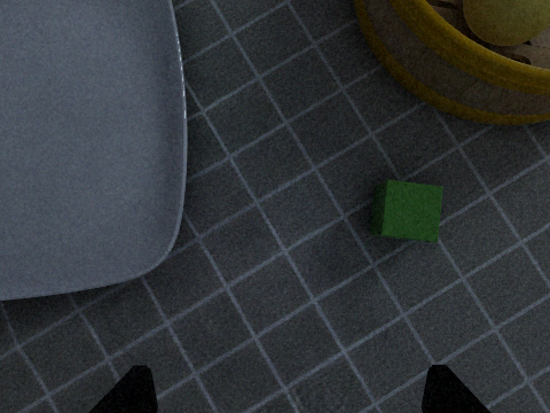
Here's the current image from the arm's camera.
Question: depth of pixel (383, 325)
A: 9.0 in
B: 5.8 in
C: 3.7 in
Answer: A

Question: depth of the green block at pixel (419, 219)
A: 12.9 in
B: 4.7 in
C: 7.8 in
D: 2.8 in
Answer: C

Question: depth of pixel (100, 227)
A: 2.6 in
B: 4.0 in
C: 9.4 in
D: 6.1 in
Answer: C

Question: depth of pixel (364, 405)
A: 8.8 in
B: 13.1 in
Answer: A

Question: depth of pixel (0, 102)
A: 19.1 in
B: 9.8 in
C: 71.6 in
D: 37.0 in
Answer: B

Question: depth of pixel (532, 232)
A: 2.3 in
B: 3.6 in
C: 8.9 in
D: 5.6 in
Answer: C

